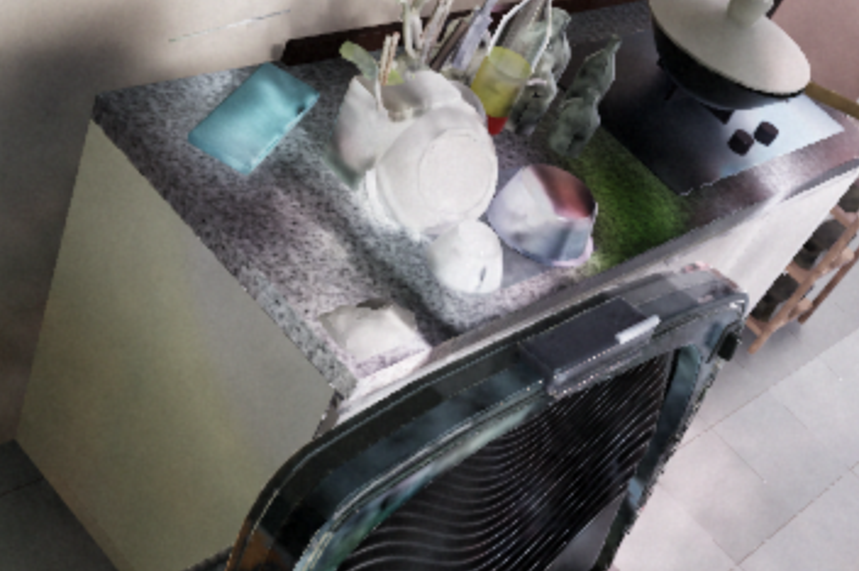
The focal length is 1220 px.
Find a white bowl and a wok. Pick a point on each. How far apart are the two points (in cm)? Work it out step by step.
White bowl: pixel (452, 262), depth ≈ 171.7 cm
Wok: pixel (718, 91), depth ≈ 224.3 cm
Offset in the image plane ≈ 61.8 cm
Depth offset = 224.3 - 171.7 = 52.6 cm
Straight-line distance = sqrt(offset in the image plane^2 + depth offset^2) = sqrt(61.8^2 + 52.6^2) = 81.2 cm
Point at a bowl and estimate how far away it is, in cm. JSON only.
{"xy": [550, 223], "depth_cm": 182.4}
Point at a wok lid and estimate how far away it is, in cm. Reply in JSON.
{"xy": [760, 45], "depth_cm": 226.1}
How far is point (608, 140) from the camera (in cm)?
218.1
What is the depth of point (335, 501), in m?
0.670
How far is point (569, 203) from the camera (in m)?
1.853
